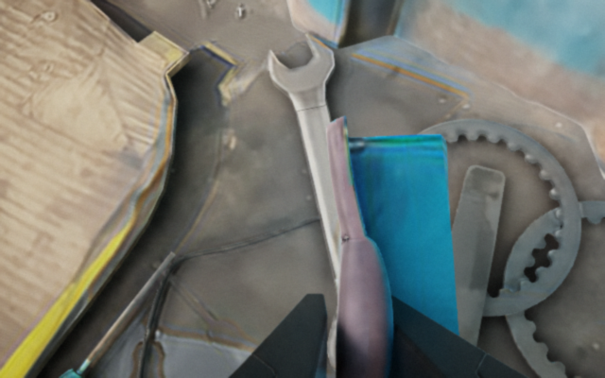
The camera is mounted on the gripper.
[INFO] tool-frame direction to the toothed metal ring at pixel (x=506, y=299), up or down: down
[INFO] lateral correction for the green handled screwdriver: left
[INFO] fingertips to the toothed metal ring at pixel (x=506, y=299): 18.8 centimetres
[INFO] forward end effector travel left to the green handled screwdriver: 11.7 centimetres
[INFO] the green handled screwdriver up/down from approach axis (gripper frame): down: 10.1 centimetres
